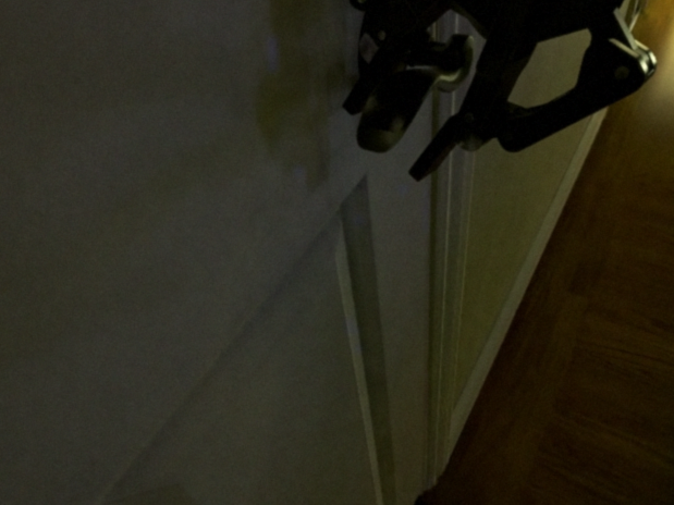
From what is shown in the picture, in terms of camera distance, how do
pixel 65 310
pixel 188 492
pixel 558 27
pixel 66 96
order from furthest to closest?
pixel 188 492
pixel 558 27
pixel 65 310
pixel 66 96

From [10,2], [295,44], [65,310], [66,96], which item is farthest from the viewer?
[295,44]

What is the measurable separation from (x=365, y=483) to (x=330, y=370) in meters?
0.254

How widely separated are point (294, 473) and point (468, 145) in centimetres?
27.6

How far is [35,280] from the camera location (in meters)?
0.163

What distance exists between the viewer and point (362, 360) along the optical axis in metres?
0.475

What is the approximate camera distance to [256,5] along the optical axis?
0.213 metres

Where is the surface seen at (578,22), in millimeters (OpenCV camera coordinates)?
(90, -86, 201)

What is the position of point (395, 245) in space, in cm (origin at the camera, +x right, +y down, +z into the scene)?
(4.8, -0.6, 43.9)

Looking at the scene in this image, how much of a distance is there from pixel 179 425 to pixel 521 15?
0.238 metres

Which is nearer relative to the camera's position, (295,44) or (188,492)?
(295,44)

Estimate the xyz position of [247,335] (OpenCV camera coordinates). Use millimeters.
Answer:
(-50, 47, 296)

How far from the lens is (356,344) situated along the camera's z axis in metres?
0.445

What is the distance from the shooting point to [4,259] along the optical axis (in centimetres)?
15.2

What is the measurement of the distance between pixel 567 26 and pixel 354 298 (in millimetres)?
262

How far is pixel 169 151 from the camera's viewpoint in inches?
7.67

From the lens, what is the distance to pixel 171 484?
0.262 m

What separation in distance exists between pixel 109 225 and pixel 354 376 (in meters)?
0.301

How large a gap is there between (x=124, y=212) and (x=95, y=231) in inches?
0.50

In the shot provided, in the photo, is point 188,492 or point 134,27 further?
point 188,492

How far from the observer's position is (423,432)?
2.590ft

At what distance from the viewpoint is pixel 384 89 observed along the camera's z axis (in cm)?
24.1

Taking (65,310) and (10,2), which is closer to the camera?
(10,2)
